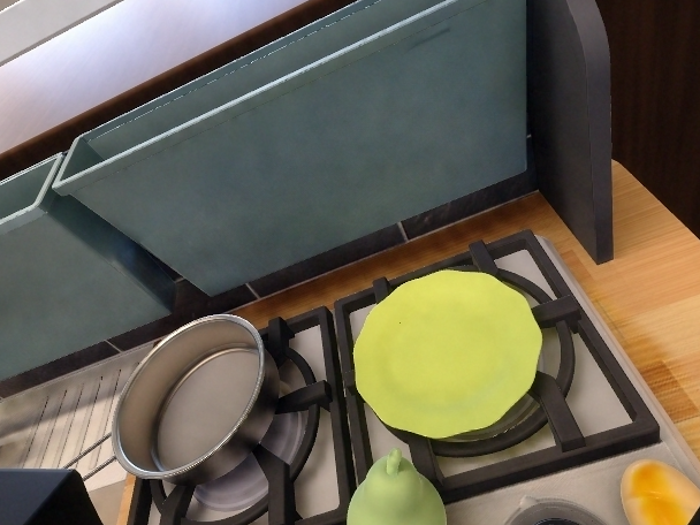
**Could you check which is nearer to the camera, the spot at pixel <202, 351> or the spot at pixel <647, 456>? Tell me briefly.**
Should be the spot at pixel <647, 456>.

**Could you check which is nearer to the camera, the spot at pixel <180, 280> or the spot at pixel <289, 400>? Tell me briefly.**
Should be the spot at pixel <289, 400>.

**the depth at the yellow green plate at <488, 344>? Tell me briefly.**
24 centimeters or so.

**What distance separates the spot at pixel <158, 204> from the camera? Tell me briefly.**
Approximately 26 centimeters.

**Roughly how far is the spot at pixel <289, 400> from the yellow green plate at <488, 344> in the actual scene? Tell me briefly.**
It comes to 11 centimeters.

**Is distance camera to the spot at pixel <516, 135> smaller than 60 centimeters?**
Yes

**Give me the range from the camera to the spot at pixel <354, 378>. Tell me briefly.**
Estimated at 26 centimeters.

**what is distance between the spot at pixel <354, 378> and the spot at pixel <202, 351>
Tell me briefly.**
Best guess: 11 centimeters.

